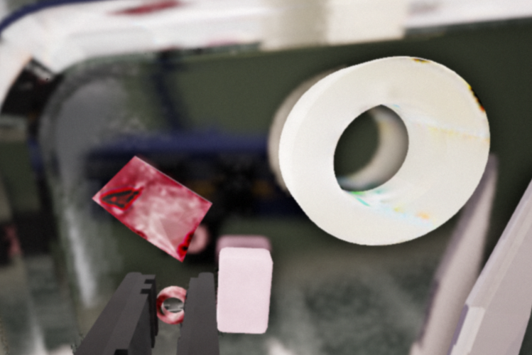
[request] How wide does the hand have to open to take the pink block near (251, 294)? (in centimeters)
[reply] 1.6 cm.
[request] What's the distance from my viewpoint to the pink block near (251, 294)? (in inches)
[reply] 3.7 in.
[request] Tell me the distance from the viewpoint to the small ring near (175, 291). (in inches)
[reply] 3.1 in.
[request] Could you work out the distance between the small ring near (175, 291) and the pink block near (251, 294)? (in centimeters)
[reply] 2.7 cm.
